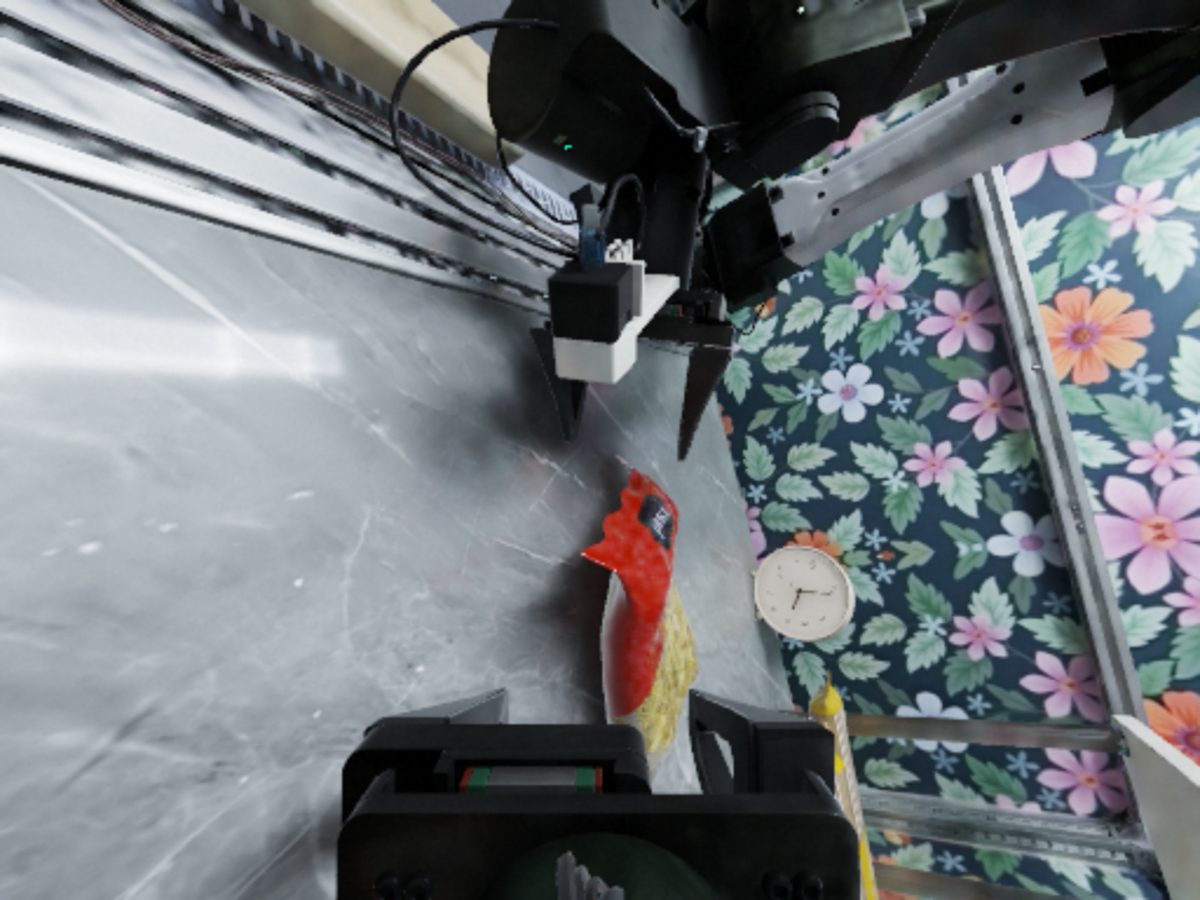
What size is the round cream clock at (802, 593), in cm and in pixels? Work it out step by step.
True size ≈ 12.3 cm
Endpoints: (802, 546), (802, 641)
Size in the image = 641 − 546 = 95 px
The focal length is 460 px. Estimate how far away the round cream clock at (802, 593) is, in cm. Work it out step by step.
Depth = focal length × true size / size in the image = 460 × 12.3 / 95 = 59.6 cm
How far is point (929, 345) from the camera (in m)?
0.661
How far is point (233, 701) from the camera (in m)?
0.151
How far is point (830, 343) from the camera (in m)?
0.723
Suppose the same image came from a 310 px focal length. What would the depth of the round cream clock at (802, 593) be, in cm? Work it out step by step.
Depth = focal length × true size / size in the image = 310 × 12.3 / 95 = 40.1 cm
